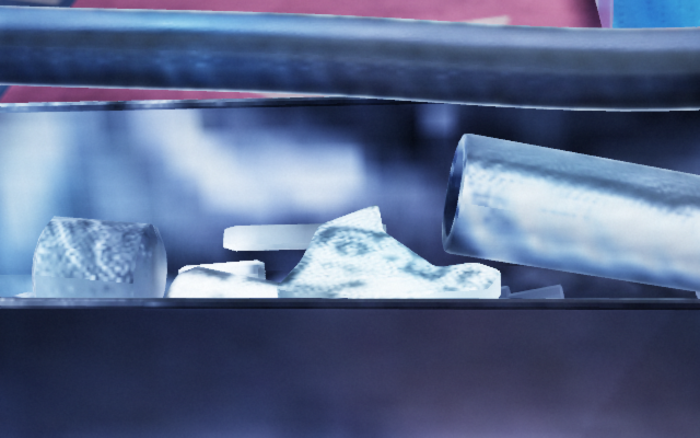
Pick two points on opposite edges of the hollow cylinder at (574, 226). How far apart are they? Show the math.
Real size ≈ 3.0 cm
Edge pixels: (568, 271), (586, 154)
Size in the image = √((586 - 568)² + (271 - 154)²) = 118 px
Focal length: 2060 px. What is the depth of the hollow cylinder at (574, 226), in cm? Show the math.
Depth = focal length · real size / size in the image = 2060 · 3.0 / 118 = 52.4 cm
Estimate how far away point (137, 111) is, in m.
0.533
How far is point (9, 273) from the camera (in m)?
0.566
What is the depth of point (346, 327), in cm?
46.6
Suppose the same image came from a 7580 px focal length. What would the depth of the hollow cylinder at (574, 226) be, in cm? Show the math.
Depth = focal length · real size / size in the image = 7580 · 3.0 / 118 = 192.7 cm
